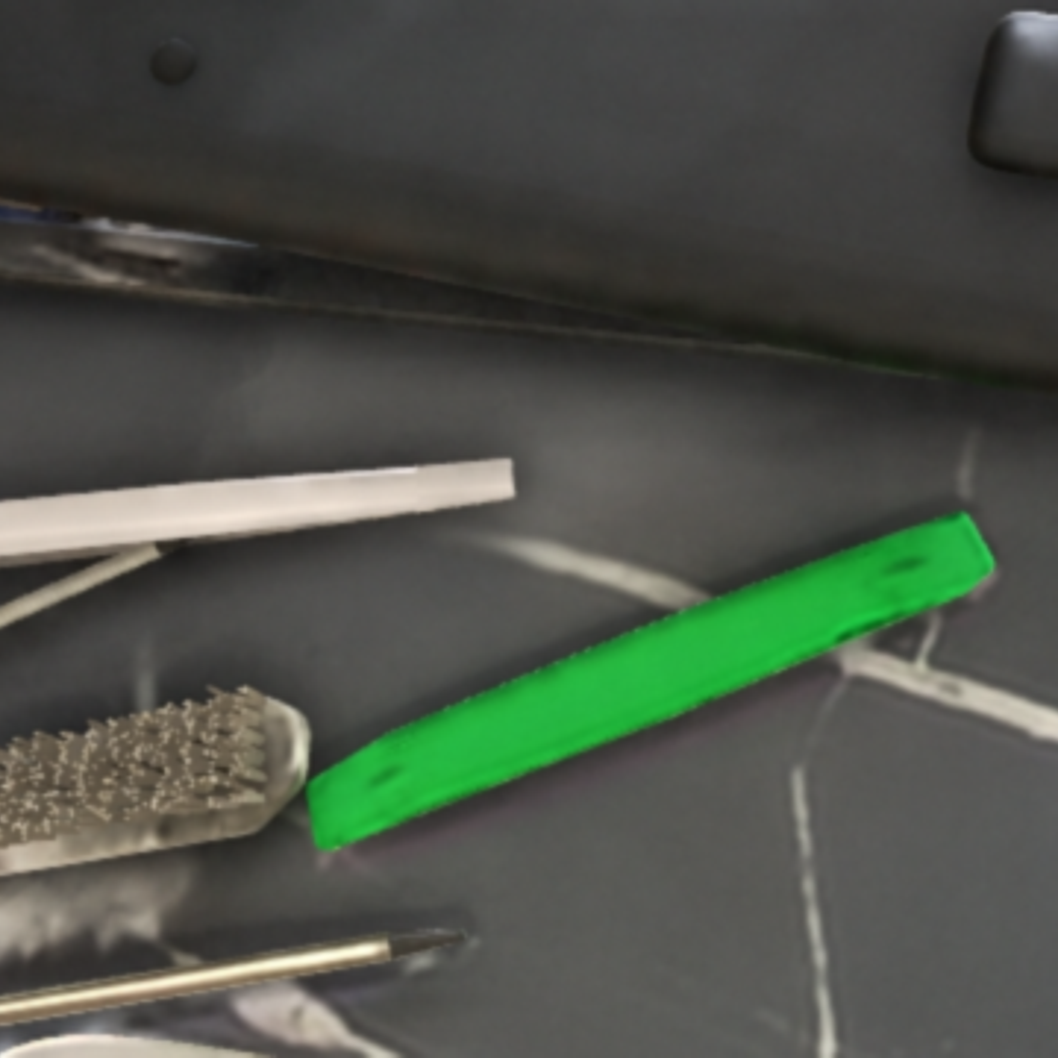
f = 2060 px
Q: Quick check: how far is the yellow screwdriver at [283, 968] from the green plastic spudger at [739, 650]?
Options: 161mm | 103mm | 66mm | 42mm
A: 66mm
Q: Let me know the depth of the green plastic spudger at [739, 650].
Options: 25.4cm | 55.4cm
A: 25.4cm
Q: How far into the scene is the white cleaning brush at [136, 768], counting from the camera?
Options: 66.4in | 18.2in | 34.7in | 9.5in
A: 9.5in
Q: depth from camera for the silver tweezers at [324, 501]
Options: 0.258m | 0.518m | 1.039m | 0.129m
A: 0.258m
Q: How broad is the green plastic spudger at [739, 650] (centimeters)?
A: 1.2cm
